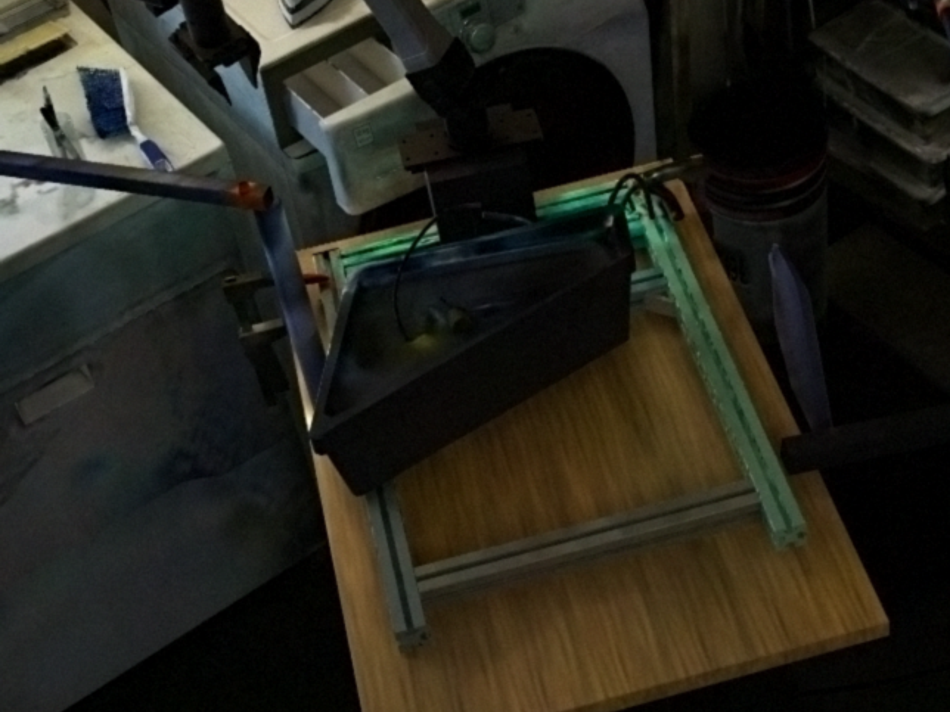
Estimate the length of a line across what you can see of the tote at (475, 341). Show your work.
Real size ≈ 23.8 cm
Endpoints: (421, 249), (513, 406)
Apparent size = √((513 − 421)² + (406 − 249)²) = 182 px
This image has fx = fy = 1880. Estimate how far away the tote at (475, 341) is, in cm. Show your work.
Depth = focal length × real size / apparent size = 1880 × 23.8 / 182 = 245.8 cm
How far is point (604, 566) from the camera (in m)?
2.281
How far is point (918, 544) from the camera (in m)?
3.331
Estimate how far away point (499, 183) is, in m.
2.611
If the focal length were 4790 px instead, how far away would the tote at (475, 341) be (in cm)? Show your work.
Depth = focal length × real size / apparent size = 4790 × 23.8 / 182 = 626.4 cm
